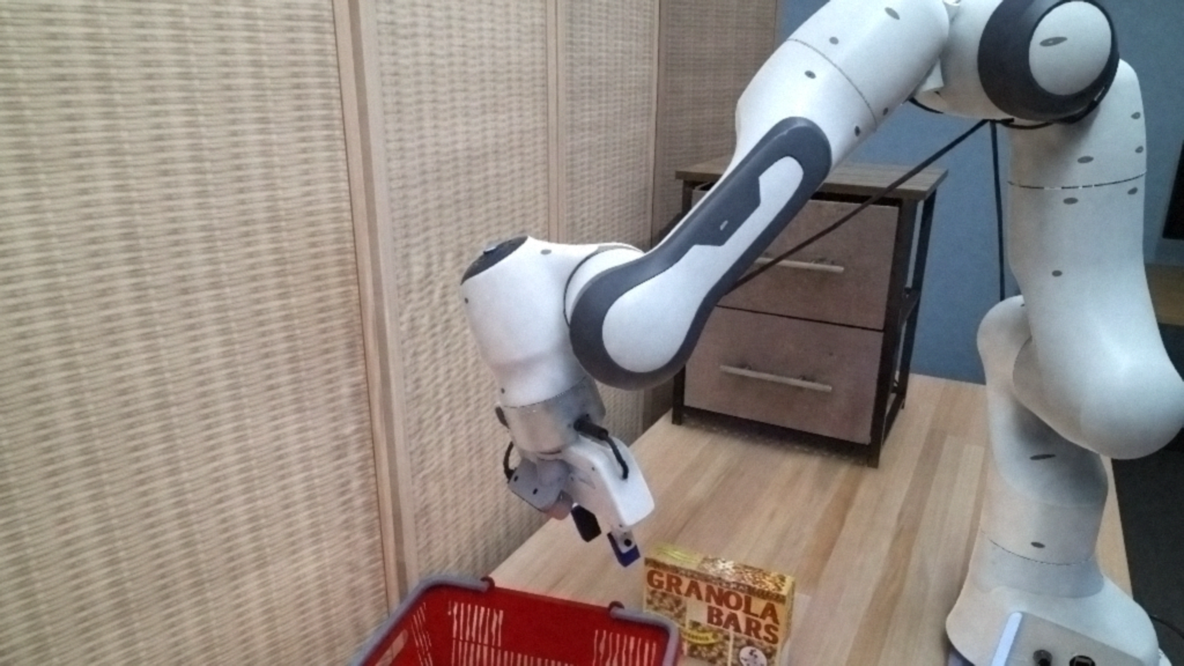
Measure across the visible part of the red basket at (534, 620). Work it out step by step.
True size ≈ 27.1 cm
Edges: (387, 620), (670, 620)
Size in pixels = 670 − 387 = 283 px
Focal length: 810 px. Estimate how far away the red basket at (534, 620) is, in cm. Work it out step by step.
Distance from the camera = focal length × true size ÷ size in pixels = 810 × 27.1 ÷ 283 = 77.6 cm
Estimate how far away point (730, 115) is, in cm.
165.2
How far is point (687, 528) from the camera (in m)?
1.198
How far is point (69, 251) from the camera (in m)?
0.647
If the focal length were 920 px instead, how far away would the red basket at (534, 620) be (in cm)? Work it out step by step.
Distance from the camera = focal length × true size ÷ size in pixels = 920 × 27.1 ÷ 283 = 88.1 cm
